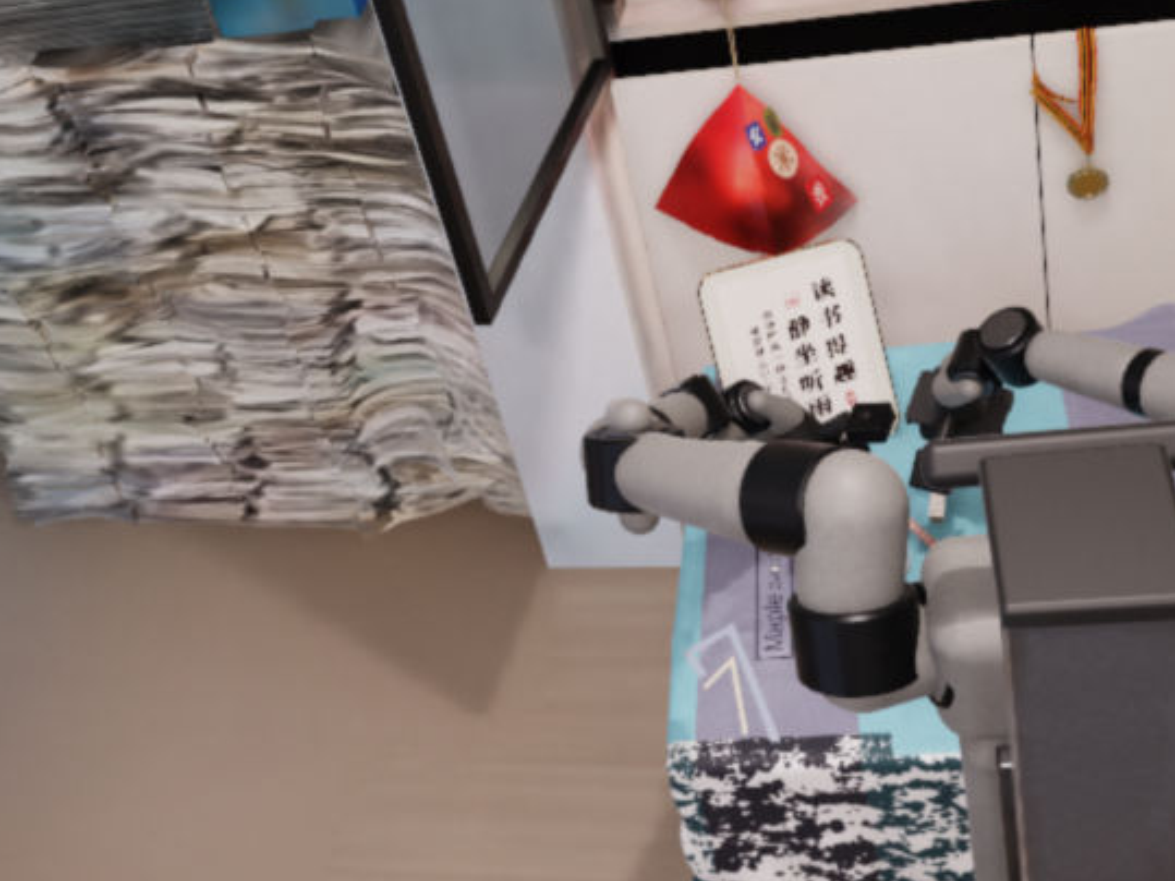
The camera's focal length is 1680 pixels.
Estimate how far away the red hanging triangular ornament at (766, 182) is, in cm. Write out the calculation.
True size ≈ 21.5 cm
Endpoints: (693, 137), (834, 224)
Size in pixels = sqrt((834 - 693)^2 + (224 - 137)^2) = 166 px
Depth = focal length * true size / size in pixels = 1680 * 21.5 / 166 = 217.6 cm
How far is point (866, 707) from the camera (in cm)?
123.9
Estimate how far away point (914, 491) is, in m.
1.939
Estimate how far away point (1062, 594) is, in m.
0.948
